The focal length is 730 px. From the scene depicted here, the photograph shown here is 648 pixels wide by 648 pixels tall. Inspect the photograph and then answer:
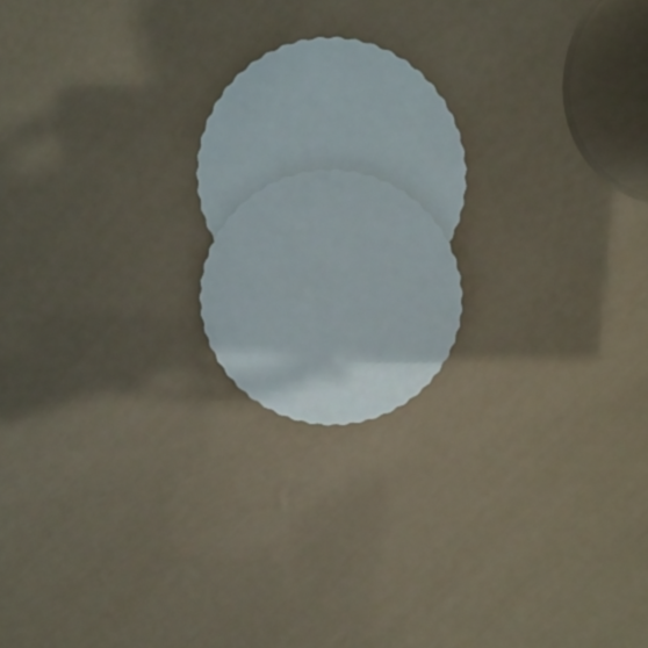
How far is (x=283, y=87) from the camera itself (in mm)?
213

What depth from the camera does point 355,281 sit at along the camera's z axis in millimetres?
221

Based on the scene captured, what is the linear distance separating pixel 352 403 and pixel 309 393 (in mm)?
14

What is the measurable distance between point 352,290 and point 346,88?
59 mm

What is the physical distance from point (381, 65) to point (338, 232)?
49 millimetres

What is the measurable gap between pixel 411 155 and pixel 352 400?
7.7cm

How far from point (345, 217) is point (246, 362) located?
0.178ft

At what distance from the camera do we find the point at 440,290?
22.1 cm

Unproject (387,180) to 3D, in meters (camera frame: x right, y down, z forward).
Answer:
(0.019, -0.043, 0.217)

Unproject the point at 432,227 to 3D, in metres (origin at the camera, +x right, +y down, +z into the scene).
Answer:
(0.032, -0.029, 0.217)

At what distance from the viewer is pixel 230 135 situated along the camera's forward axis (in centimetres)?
21.6

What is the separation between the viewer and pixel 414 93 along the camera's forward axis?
21.2 centimetres

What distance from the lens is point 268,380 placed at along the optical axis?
22.9 cm

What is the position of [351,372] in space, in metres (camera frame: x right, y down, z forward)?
(0.009, 0.015, 0.228)

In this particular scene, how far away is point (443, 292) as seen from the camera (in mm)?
221

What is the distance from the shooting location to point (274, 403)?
0.759 feet

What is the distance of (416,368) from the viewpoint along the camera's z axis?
0.745ft
